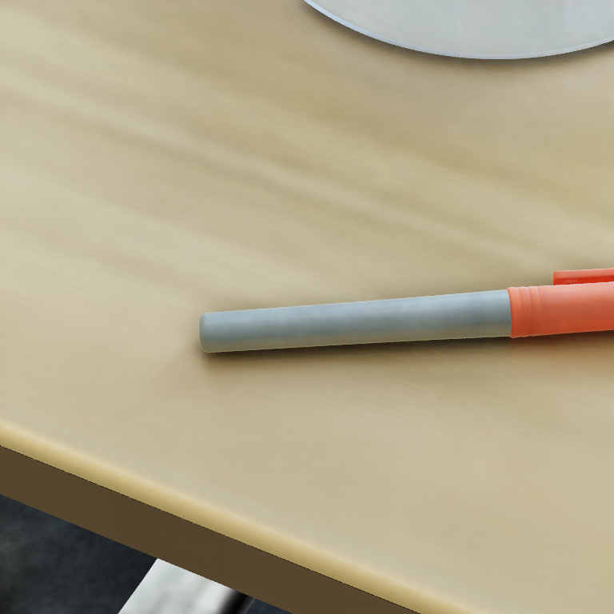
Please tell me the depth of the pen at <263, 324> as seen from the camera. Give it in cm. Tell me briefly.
Somewhere near 42.9cm.
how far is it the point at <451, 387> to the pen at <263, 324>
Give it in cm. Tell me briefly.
Around 4.8cm, point to point.
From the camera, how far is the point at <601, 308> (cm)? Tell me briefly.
About 42.9cm.
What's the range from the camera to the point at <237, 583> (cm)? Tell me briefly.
42.4cm or so.
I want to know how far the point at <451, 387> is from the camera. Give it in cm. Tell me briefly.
Roughly 42.9cm.
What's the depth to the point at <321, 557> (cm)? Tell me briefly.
Around 40.1cm.
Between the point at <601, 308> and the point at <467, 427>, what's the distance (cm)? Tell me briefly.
Around 4.4cm, point to point.
